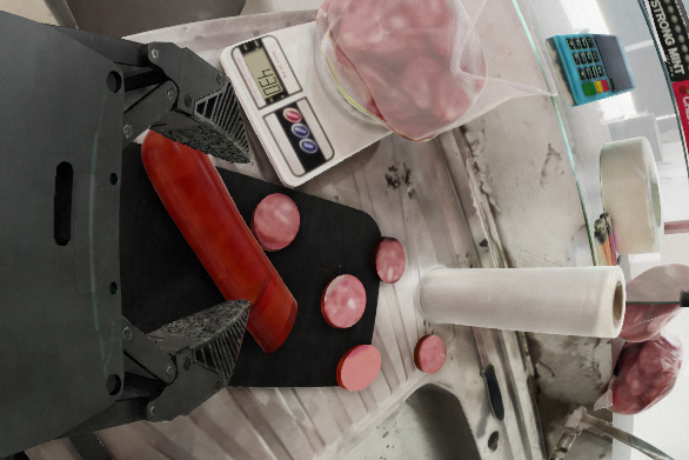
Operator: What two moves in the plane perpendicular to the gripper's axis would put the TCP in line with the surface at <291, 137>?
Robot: 13 mm left and 80 mm up
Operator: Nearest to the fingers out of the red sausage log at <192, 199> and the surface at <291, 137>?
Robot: The red sausage log at <192, 199>
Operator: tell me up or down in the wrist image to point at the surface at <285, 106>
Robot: Up
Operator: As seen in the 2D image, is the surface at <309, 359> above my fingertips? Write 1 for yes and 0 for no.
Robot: 0
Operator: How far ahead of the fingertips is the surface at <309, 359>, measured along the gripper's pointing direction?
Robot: 117 mm
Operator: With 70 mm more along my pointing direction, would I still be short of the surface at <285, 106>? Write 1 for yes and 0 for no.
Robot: 1
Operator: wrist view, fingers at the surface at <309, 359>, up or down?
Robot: Down
